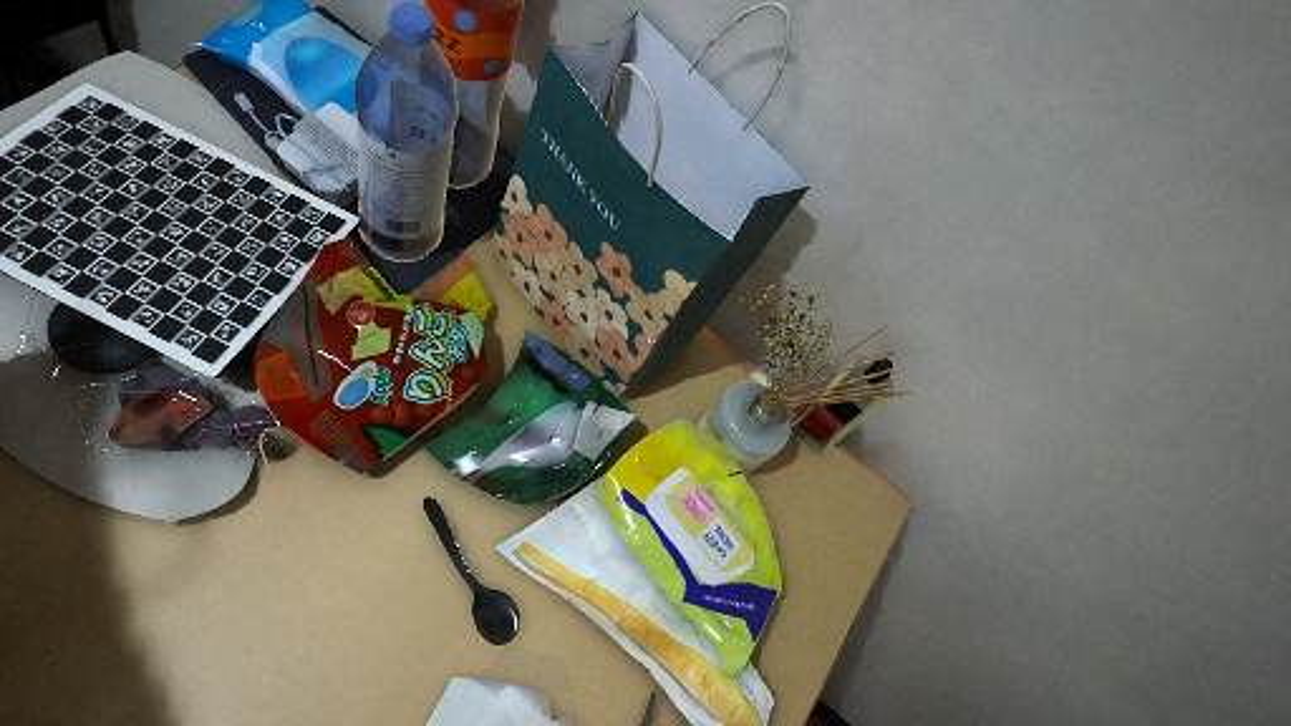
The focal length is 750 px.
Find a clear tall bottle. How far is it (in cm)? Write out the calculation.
Position in the image: (392, 152)
Edges: (358, 134), (453, 130)
Span in the image = sqrt((453 - 358)**2 + (134 - 130)**2) = 95 px
True span ~ 7.8 cm
Depth = focal length * true span / span in the image = 750 * 7.8 / 95 = 61.6 cm
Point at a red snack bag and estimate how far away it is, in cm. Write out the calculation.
Position in the image: (349, 381)
Edges: (282, 305), (440, 416)
Span in the image = sqrt((440 - 282)**2 + (416 - 305)**2) = 193 px
True span ~ 16.2 cm
Depth = focal length * true span / span in the image = 750 * 16.2 / 193 = 63.0 cm
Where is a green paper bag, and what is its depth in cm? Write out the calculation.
Position in the image: (596, 200)
Edges: (540, 76), (763, 251)
Span in the image = sqrt((763 - 540)**2 + (251 - 76)**2) = 283 px
True span ~ 23.4 cm
Depth = focal length * true span / span in the image = 750 * 23.4 / 283 = 62.0 cm
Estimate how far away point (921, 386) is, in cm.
74.0
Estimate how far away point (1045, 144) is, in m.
0.53
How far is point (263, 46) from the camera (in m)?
0.78
